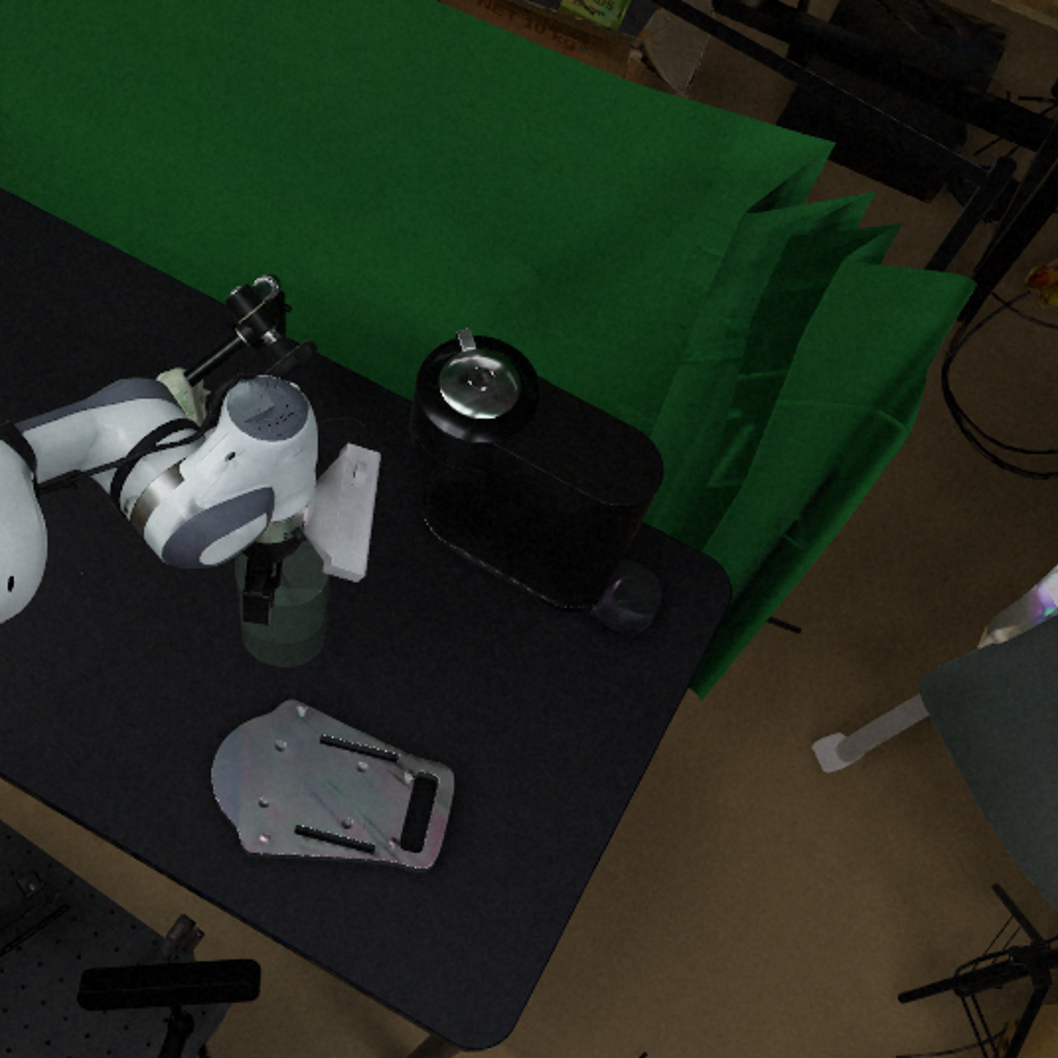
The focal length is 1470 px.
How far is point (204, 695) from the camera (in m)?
1.773
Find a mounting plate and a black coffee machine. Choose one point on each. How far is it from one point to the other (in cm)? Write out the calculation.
Mounting plate: at (269, 792), depth ≈ 170.6 cm
Black coffee machine: at (563, 472), depth ≈ 158.9 cm
Gap in the image plane ≈ 48.8 cm
Depth gap = 170.6 - 158.9 = 11.7 cm
Distance = √(gap in the image plane² + depth gap²) = √(48.8² + 11.7²) = 50.2 cm
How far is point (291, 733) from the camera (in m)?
1.737
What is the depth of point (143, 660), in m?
1.787
